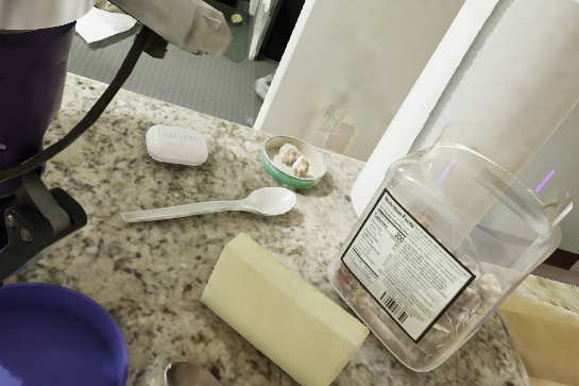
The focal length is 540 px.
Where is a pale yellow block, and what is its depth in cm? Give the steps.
Location: (271, 316)
Edge pixels: (217, 262), (345, 365)
Apparent size = √((345 − 217)² + (365 − 262)²) = 164 px
True size ≈ 11.4 cm
Depth = focal length × true size ÷ apparent size = 540 × 11.4 ÷ 164 = 37.5 cm
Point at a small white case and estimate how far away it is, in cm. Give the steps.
Location: (166, 136)
Edge pixels: (146, 140), (207, 149)
Apparent size = √((207 − 146)² + (149 − 140)²) = 62 px
True size ≈ 5.8 cm
Depth = focal length × true size ÷ apparent size = 540 × 5.8 ÷ 62 = 50.5 cm
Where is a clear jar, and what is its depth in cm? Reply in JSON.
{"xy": [472, 231], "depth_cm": 37.7}
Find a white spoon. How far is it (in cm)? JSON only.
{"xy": [264, 203], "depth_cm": 53.5}
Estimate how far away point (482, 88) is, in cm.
46.4
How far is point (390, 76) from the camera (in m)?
1.912
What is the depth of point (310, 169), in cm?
61.3
